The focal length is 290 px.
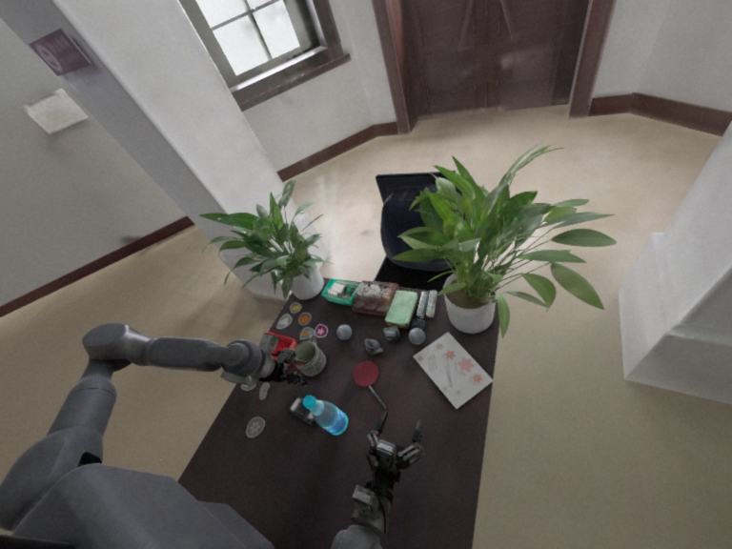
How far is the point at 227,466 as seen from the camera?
952 mm

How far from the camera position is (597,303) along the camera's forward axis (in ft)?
2.06

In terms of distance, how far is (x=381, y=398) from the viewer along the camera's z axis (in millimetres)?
946

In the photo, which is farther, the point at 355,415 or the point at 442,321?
the point at 442,321

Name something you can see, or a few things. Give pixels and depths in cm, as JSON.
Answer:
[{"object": "grey green patterned mug", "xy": [306, 353], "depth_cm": 111.2}, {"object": "water bottle", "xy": [326, 418], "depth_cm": 81.7}, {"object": "brown flat case", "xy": [364, 305], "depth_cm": 115.8}, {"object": "potted plant", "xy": [303, 271], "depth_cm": 117.9}, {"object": "white printed leaflet", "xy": [455, 367], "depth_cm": 93.7}]

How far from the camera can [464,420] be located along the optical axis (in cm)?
83.9

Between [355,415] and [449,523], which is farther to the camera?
[355,415]

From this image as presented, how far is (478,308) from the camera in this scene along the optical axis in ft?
2.87

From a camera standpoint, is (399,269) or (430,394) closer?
(430,394)

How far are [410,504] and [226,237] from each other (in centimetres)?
103.1

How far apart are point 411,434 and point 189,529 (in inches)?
22.80

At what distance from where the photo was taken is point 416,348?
102.1cm

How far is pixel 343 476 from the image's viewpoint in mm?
839

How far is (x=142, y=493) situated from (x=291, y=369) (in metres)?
0.65

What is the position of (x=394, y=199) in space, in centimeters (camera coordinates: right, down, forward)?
(13.4, -35.8, 140.7)

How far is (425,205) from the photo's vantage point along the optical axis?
790mm

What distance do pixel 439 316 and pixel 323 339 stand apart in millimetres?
456

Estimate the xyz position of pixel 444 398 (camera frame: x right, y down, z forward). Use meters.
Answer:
(0.238, 0.377, 0.892)
